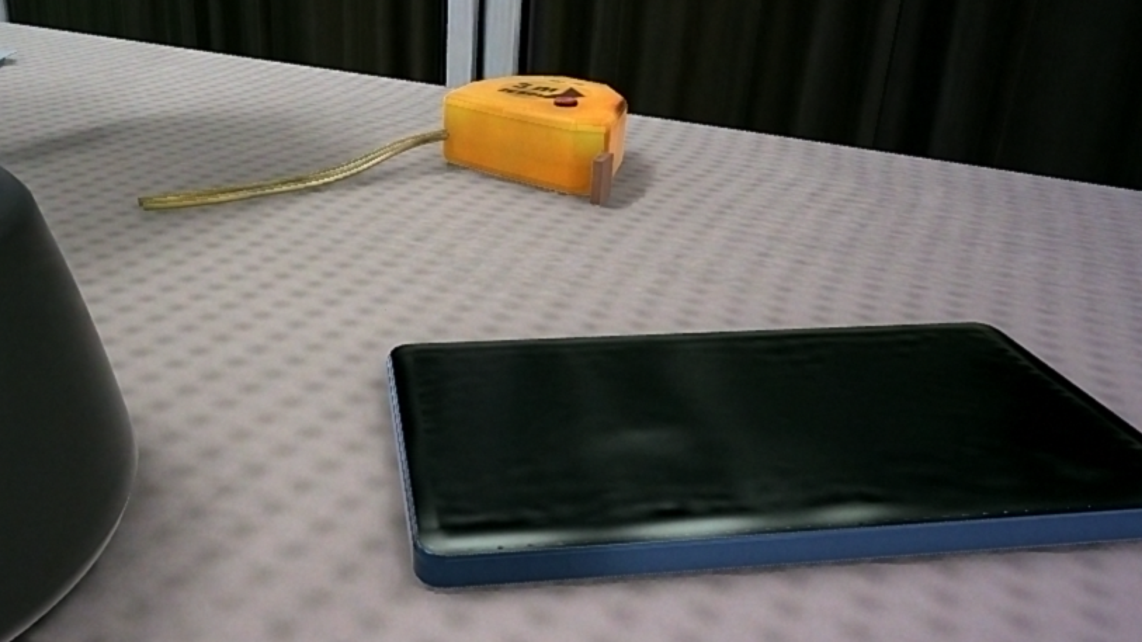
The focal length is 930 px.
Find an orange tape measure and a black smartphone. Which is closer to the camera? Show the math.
Orange tape measure: at (517, 146), depth ≈ 35.9 cm
Black smartphone: at (885, 457), depth ≈ 18.4 cm
Depths: 18.4 < 35.9
Answer: black smartphone
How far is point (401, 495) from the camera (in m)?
0.184
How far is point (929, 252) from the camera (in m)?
0.307
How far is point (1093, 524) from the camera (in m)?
0.172
